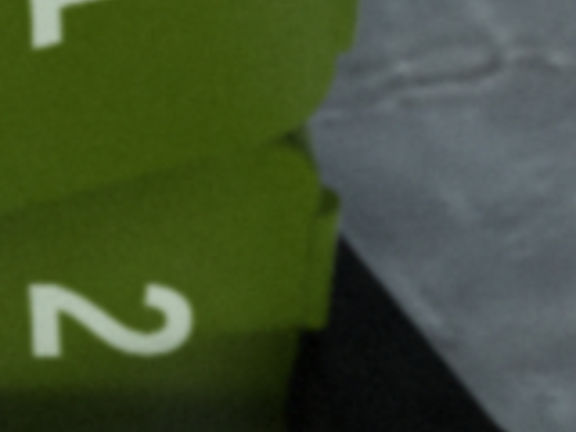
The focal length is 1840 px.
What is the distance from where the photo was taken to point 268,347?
11.5 centimetres

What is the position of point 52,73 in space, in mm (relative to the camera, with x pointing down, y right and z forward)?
(-7, -12, 90)

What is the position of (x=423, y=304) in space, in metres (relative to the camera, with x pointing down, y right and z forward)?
(0.008, 0.012, 0.168)

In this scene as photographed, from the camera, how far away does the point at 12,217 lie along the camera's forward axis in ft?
0.34

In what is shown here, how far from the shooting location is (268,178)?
10.4cm

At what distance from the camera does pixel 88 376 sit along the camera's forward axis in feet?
0.38

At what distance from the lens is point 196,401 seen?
4.65 inches

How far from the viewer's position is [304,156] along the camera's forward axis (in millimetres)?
104

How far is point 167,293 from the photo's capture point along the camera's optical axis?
11.0cm

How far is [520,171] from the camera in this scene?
15.7 cm

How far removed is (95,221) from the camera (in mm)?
105
